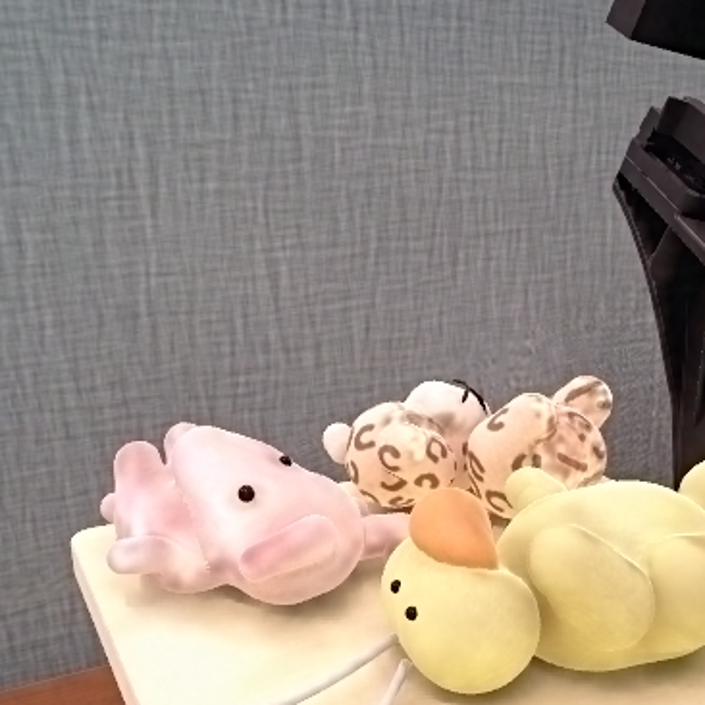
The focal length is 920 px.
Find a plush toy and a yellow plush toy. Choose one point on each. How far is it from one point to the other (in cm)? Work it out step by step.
Plush toy: at (183, 522), depth ~ 19.4 cm
Yellow plush toy: at (592, 551), depth ~ 14.5 cm
Offset in the image plane ~ 7.2 cm
Depth offset = 19.4 - 14.5 = 4.9 cm
Total distance = sqrt(offset in the image plane**2 + depth offset**2) = sqrt(7.2**2 + 4.9**2) = 8.7 cm
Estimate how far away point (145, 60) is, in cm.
33.5
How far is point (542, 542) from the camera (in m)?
0.15
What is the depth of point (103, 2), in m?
0.33
